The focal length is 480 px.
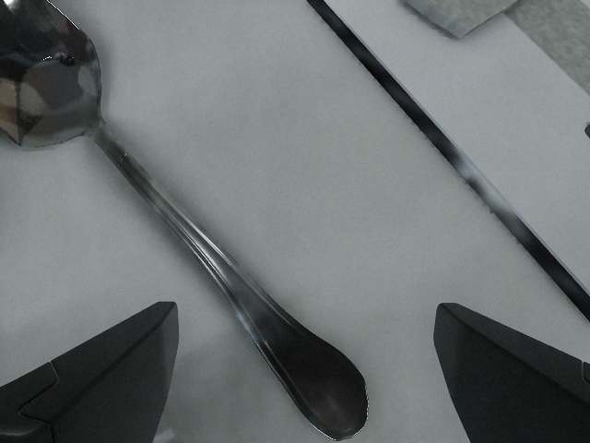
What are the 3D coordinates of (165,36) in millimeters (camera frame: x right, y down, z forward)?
(-53, -76, 198)

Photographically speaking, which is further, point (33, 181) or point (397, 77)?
point (397, 77)

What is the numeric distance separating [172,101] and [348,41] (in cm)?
7.6

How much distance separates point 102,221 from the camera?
165 millimetres

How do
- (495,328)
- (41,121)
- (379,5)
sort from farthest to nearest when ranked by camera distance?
(379,5)
(41,121)
(495,328)

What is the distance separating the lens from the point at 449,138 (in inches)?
7.12

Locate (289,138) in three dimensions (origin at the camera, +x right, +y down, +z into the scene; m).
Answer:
(-0.002, -0.031, 0.182)

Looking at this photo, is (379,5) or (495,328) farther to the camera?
(379,5)

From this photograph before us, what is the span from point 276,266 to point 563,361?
9.8 cm

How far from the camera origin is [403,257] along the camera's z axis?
0.166 m

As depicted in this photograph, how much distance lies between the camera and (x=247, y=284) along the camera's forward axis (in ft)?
0.507

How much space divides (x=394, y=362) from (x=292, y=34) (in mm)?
136

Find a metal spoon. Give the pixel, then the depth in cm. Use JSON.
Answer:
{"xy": [58, 67], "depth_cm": 18.8}

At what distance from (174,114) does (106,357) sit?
0.125 metres

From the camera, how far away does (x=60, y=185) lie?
17.0 centimetres

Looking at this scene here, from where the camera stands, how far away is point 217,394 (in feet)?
0.478

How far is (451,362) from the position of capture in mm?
102

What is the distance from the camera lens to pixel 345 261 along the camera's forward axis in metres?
0.165
